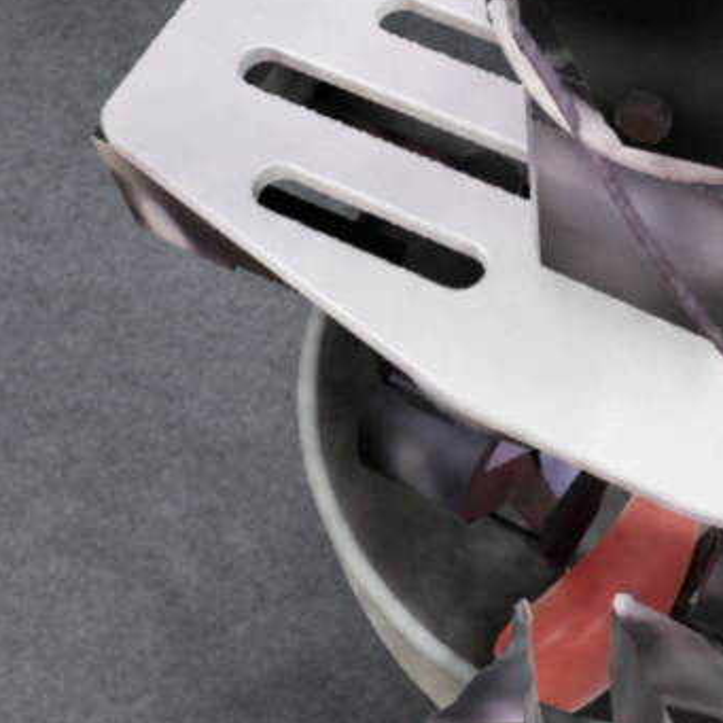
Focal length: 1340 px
Operator: How far away from the viewer does point (104, 490) sit (mm)? Number only.
Robot: 292
Operator: distance from camera to point (68, 518) (mm)? Number only.
Robot: 290
Operator: Along the viewing direction, how far away is point (213, 177) (mm)? Number only.
Robot: 167
Operator: Of point (391, 270) and point (62, 227), which lies nearer to the camera?
Robot: point (391, 270)
